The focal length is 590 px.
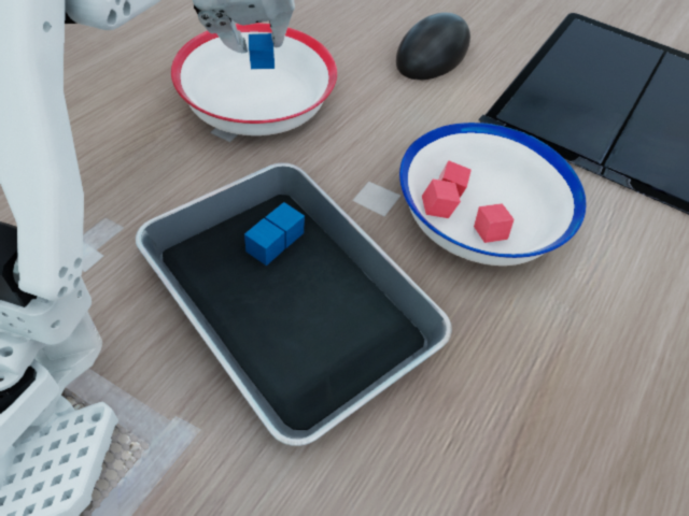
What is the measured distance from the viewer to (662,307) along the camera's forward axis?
43.2cm

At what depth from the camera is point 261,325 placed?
392 millimetres

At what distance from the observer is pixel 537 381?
38.7cm

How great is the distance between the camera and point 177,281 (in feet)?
1.347

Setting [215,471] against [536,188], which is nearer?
[215,471]

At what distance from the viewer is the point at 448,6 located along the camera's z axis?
2.202ft

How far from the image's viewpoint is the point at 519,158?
48.9 centimetres

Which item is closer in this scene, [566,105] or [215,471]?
[215,471]

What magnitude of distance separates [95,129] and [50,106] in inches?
11.81

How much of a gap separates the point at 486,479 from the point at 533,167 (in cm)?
25.8

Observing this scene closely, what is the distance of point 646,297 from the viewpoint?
0.437 metres

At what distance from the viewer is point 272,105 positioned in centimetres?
53.3

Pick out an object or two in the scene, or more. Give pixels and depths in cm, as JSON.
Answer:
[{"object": "blue block", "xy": [294, 230], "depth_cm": 42.7}, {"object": "grey tray", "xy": [426, 312], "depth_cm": 39.1}, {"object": "mouse", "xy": [425, 52], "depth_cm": 56.6}, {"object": "red block", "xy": [496, 226], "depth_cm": 43.7}]

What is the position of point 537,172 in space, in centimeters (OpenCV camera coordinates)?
(15.8, -7.0, 48.1)

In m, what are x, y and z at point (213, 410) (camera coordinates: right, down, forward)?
(-0.079, 0.093, 0.357)

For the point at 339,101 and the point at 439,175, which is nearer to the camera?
the point at 439,175

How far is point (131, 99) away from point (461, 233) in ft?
1.037

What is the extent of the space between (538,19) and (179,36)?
39.9 cm
